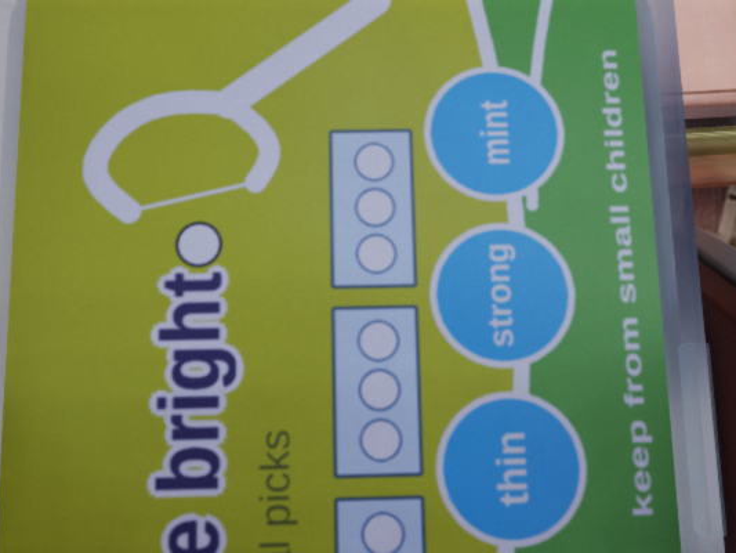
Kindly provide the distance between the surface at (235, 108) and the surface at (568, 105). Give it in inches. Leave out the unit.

1.0

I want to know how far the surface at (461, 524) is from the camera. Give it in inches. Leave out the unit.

2.0

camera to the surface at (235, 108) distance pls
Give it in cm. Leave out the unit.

5.5

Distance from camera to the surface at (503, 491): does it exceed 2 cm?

yes

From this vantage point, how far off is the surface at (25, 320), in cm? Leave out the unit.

5.2

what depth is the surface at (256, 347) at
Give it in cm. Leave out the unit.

5.2

